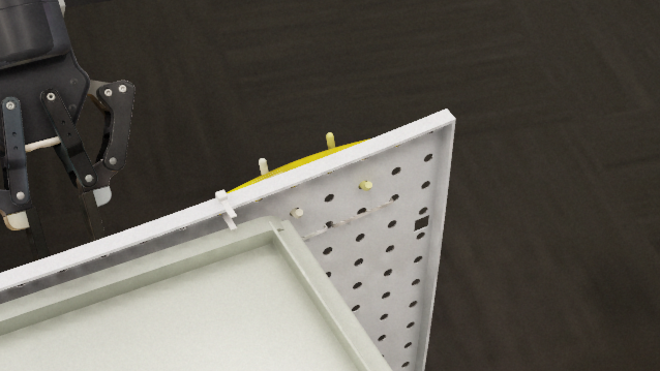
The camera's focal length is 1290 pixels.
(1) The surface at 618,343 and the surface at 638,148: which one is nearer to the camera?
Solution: The surface at 618,343.
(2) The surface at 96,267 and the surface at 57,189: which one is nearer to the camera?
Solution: The surface at 96,267.
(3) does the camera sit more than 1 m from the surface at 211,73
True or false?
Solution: True.
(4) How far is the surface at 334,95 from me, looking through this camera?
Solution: Roughly 2.56 m.
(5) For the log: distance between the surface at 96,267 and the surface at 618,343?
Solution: Roughly 1.53 m.
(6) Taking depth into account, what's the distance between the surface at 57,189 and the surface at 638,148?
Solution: Roughly 1.10 m.
